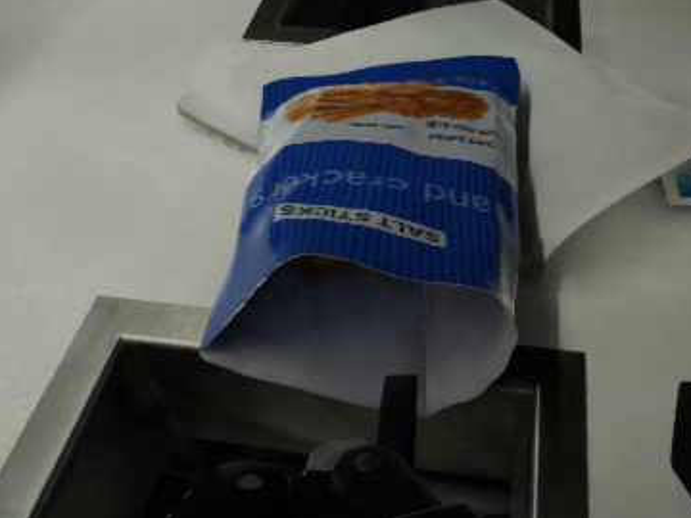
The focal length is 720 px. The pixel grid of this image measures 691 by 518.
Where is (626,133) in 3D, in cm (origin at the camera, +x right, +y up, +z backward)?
(12.6, 5.6, -31.1)

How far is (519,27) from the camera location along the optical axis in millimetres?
390

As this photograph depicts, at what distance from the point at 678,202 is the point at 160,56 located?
0.278 meters

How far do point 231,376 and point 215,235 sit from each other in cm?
6.3

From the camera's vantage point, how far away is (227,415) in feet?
1.020

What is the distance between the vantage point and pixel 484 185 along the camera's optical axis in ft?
0.817

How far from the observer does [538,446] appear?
23.4 centimetres

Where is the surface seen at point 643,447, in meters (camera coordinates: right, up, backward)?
(0.099, -0.063, -0.232)

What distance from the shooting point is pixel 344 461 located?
118mm

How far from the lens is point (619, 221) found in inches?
11.76

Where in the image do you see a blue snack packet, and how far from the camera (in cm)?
(444, 319), 26.1 cm

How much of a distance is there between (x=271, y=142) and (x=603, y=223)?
0.468 feet

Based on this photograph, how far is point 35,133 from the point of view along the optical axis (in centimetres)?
36.5

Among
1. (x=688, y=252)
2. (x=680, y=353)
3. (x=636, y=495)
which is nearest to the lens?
(x=636, y=495)

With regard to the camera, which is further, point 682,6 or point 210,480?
point 682,6

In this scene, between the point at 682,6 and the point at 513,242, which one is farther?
the point at 682,6

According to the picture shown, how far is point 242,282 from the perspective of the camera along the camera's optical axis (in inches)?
8.92

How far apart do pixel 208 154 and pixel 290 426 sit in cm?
13.2
